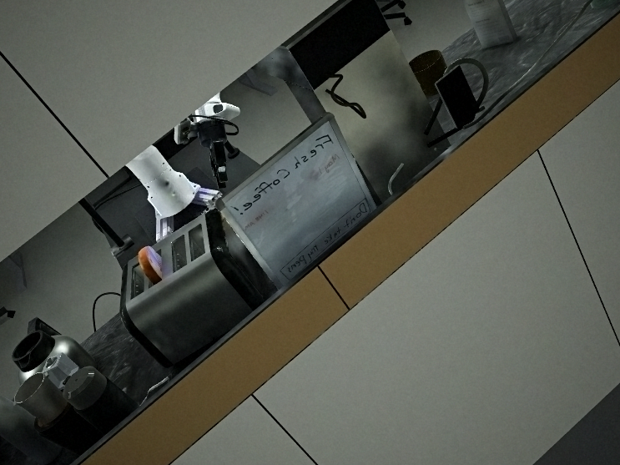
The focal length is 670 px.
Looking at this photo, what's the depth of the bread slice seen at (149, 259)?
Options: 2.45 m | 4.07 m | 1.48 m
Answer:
1.48 m
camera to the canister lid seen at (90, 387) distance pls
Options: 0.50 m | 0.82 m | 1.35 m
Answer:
1.35 m
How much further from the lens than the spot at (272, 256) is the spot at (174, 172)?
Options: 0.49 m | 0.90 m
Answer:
0.90 m
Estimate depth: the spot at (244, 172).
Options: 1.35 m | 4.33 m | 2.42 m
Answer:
2.42 m
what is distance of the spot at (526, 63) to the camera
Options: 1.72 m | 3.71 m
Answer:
1.72 m
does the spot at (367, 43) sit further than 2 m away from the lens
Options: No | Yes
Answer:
No
